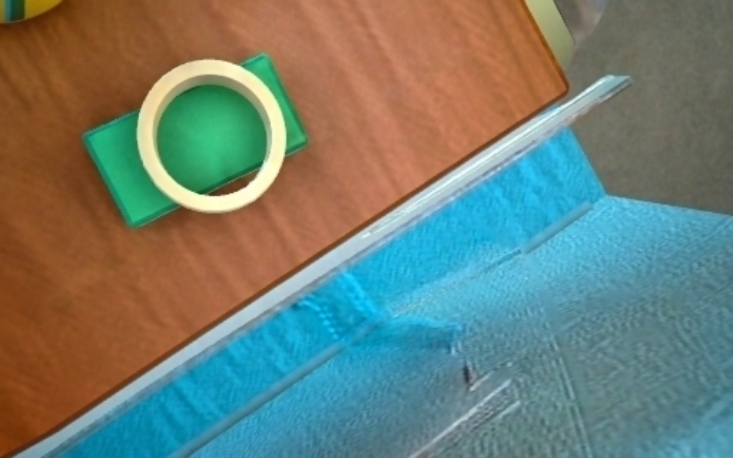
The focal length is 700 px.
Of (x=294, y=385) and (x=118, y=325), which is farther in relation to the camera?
(x=294, y=385)

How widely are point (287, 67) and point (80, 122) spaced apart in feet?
0.232

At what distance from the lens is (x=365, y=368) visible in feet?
1.550

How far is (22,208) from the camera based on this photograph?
0.740ft

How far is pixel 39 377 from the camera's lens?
0.228 metres

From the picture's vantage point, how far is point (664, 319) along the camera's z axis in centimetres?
38.5

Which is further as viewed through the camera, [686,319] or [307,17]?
[686,319]

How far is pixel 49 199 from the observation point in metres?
0.227

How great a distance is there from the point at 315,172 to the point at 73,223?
0.269ft

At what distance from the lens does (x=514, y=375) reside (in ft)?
1.277

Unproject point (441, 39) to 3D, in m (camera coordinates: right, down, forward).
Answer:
(0.028, -0.070, 0.256)

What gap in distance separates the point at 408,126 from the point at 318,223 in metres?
0.048

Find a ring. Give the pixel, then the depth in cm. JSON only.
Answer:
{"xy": [192, 199], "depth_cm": 19.2}

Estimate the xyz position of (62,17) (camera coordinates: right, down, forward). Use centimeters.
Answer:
(-9.9, -6.8, 22.7)

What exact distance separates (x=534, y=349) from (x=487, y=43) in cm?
20.8

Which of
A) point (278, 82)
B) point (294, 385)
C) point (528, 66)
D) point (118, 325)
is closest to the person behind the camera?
point (278, 82)

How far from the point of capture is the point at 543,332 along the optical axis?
1.379 ft

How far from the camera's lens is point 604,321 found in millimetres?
407
